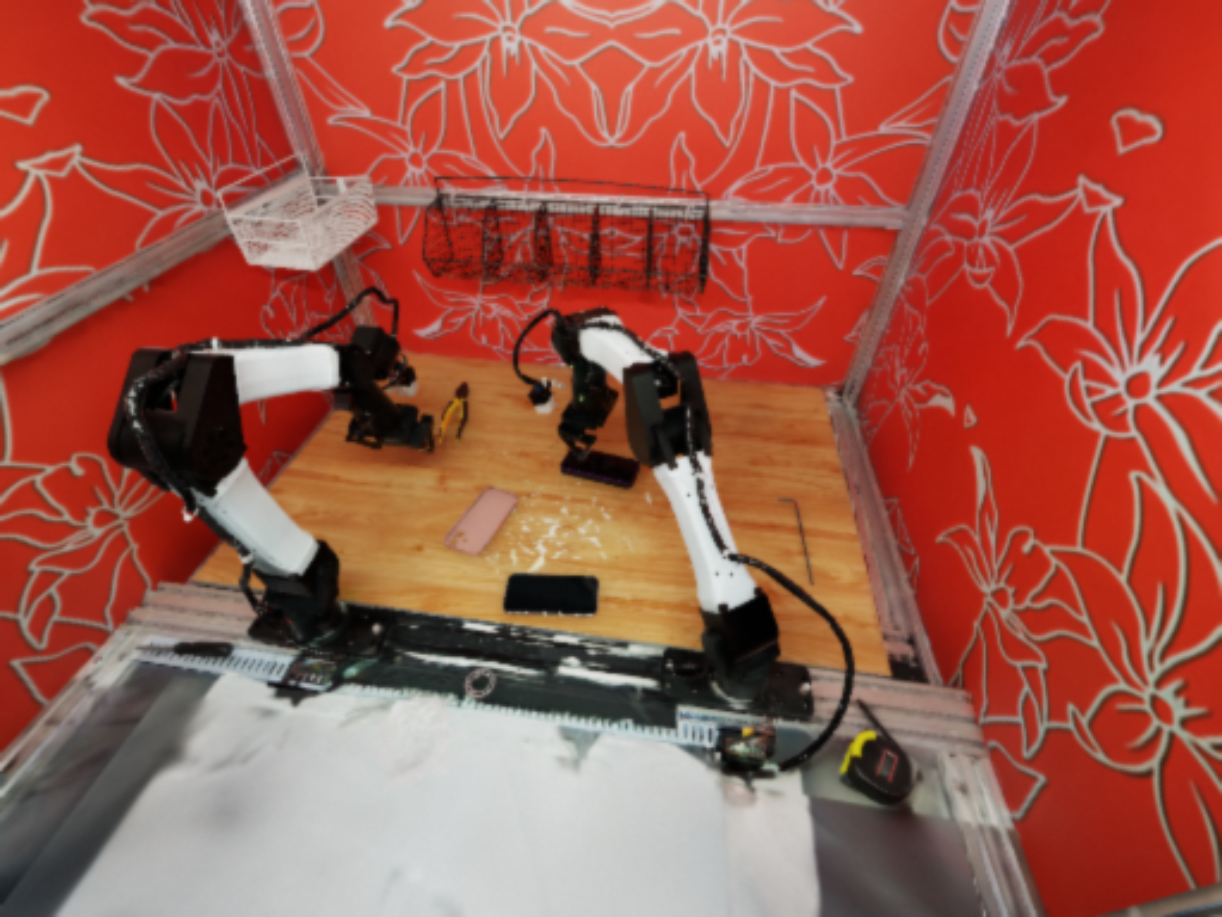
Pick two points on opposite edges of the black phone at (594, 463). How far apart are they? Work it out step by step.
Actual size ≈ 14.5 cm
Edges: (566, 457), (637, 473)
Size in the image = sqrt((637 - 566)^2 + (473 - 457)^2) = 73 px
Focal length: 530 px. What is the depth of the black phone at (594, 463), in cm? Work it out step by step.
Distance from the camera = focal length * actual size / size in the image = 530 * 14.5 / 73 = 105.3 cm
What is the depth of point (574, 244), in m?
1.160
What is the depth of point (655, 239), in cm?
112.8
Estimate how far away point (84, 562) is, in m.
0.756
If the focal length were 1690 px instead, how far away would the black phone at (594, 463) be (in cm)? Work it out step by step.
Distance from the camera = focal length * actual size / size in the image = 1690 * 14.5 / 73 = 335.7 cm
